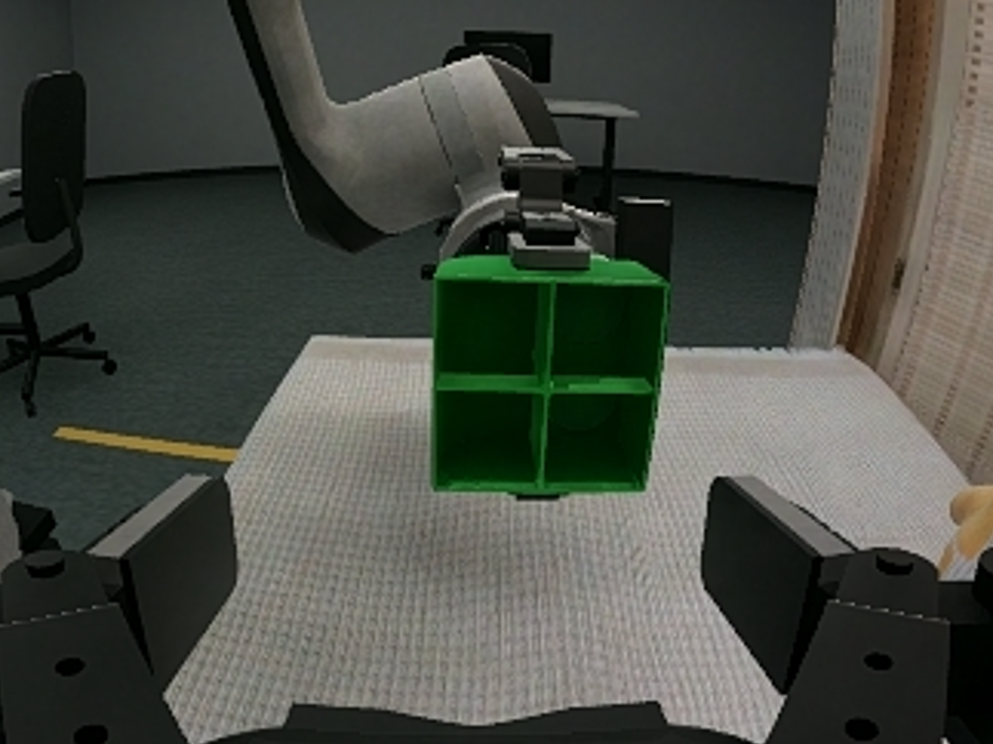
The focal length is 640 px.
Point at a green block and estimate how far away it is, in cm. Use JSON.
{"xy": [518, 364], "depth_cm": 20.8}
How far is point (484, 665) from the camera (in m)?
0.366
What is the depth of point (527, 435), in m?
0.215
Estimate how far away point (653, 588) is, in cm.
42.1
